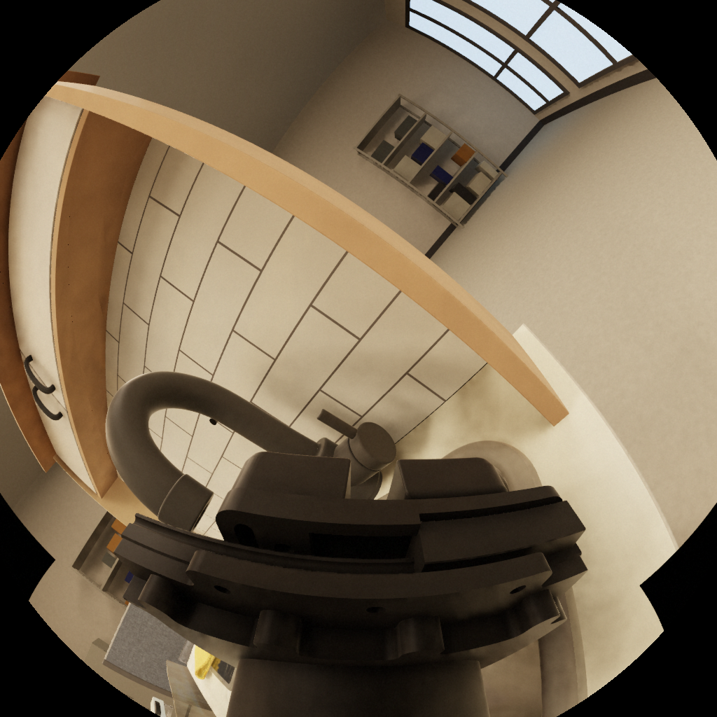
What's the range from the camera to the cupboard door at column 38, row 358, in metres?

around 0.159 metres

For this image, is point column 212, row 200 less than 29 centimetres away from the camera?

yes

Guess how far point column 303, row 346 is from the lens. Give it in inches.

around 7.2 inches

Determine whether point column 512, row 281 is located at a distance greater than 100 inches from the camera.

no

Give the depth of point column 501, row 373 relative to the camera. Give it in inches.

around 3.5 inches

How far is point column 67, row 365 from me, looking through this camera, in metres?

around 0.160 metres

